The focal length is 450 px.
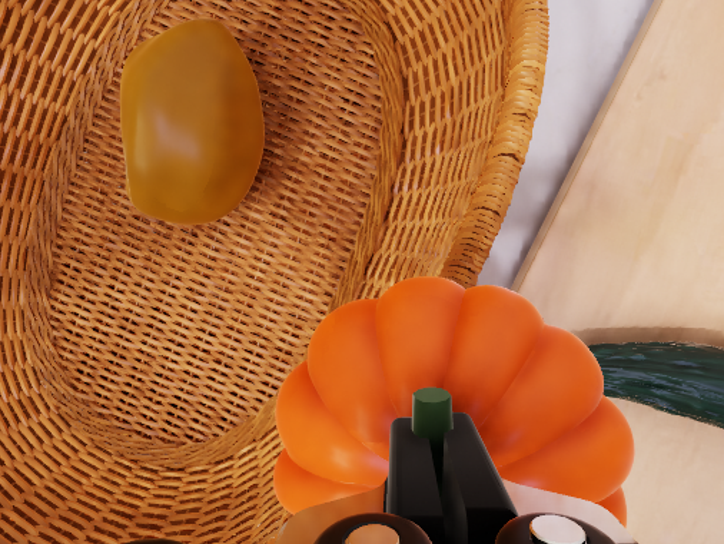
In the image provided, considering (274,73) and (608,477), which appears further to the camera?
(274,73)

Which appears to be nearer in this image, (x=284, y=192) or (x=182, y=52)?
(x=182, y=52)

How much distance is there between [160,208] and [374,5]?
146mm

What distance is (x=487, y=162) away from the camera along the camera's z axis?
17.1 centimetres

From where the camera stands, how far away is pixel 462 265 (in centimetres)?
16.2

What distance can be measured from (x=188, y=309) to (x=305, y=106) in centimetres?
12.9

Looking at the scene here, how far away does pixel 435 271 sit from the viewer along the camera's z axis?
0.198 metres

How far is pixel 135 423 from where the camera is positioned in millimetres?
267

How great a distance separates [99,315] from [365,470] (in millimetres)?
225

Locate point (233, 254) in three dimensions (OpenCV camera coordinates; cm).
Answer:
(-7.1, -1.0, 25.9)

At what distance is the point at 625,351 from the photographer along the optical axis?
0.607 ft

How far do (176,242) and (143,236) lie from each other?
0.066ft

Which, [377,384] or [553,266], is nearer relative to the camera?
[377,384]

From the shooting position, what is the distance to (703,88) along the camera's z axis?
7.69 inches

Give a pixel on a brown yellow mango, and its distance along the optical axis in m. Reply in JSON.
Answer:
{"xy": [185, 168], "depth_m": 0.203}

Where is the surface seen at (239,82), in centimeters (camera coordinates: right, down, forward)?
(-5.5, -8.7, 21.0)

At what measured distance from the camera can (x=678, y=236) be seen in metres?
0.200

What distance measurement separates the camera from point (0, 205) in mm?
258
